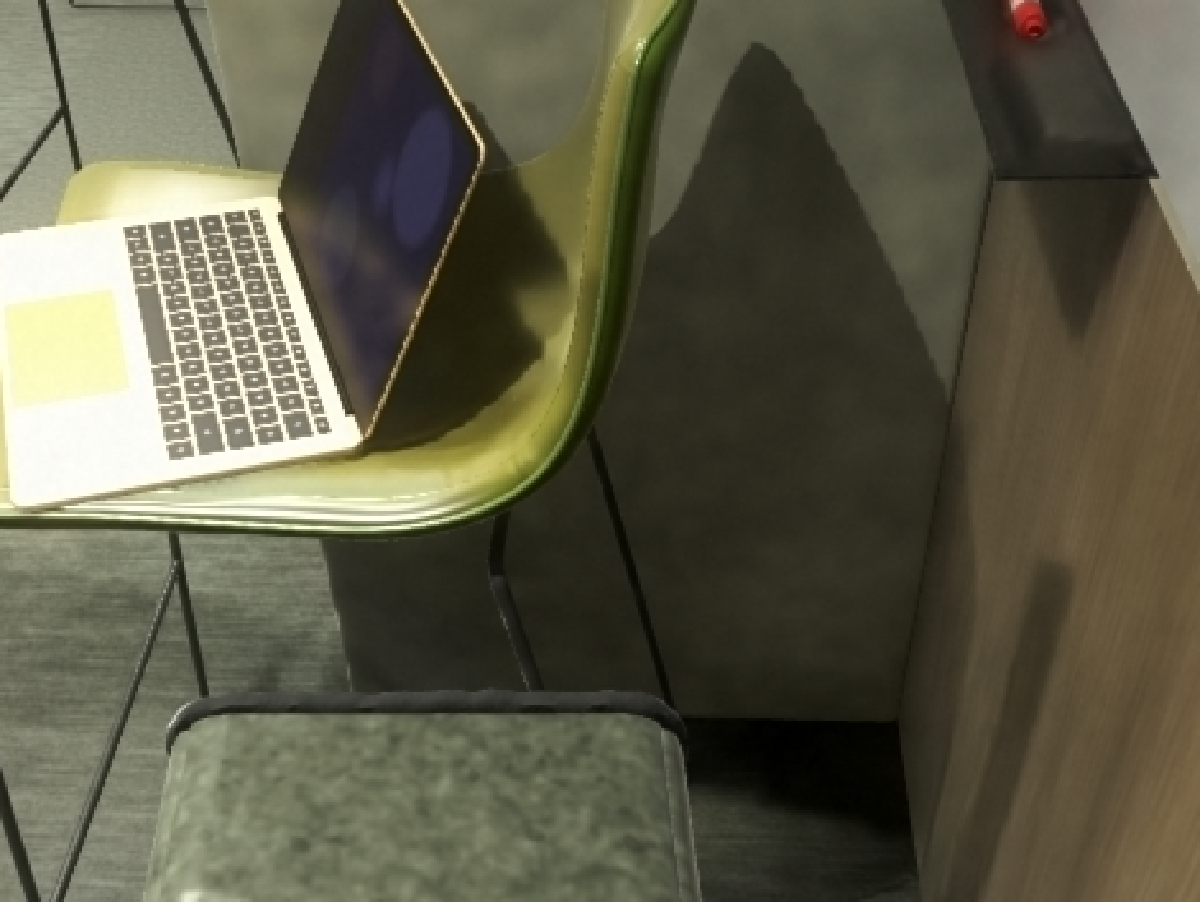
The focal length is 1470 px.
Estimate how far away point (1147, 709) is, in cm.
80.3
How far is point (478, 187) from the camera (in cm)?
113.6
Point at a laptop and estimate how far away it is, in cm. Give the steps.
Position in the image: (353, 223)
Edge pixels: (10, 480), (464, 111)
Size in the image = sqrt((464 - 10)^2 + (480 - 111)^2) = 585 px
Physical size ≈ 35.2 cm
Distance from the camera = focal length * physical size / size in the image = 1470 * 35.2 / 585 = 88.5 cm
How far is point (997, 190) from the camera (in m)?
1.190
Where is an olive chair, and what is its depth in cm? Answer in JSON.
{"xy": [537, 371], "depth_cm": 91.7}
